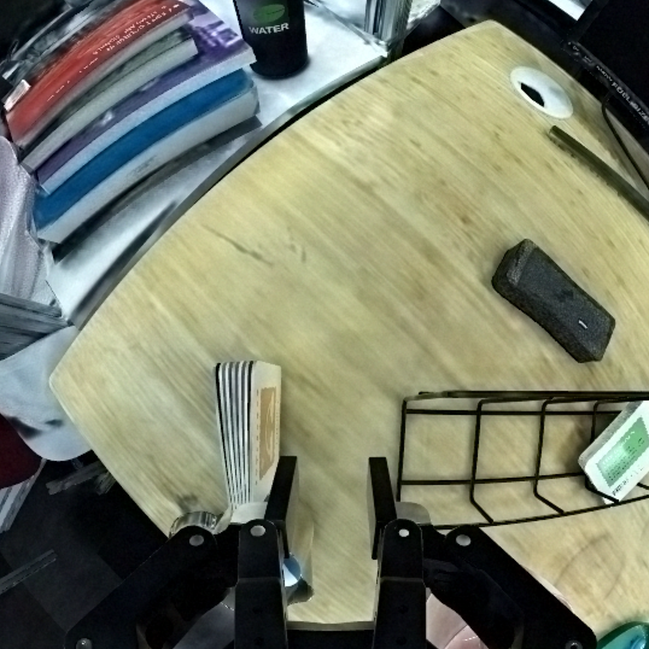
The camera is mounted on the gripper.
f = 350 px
**Need depth of the dark grey eraser near 525,275 from the camera. [mm]**
Around 262 mm.

**Need depth of pixel 197,291 from the camera. [mm]**
Around 297 mm.

**Need depth of the thick book near 139,164 from the camera. [mm]**
Around 328 mm.

**Need depth of the black wire rack near 547,395 from the camera. [mm]**
Around 170 mm.

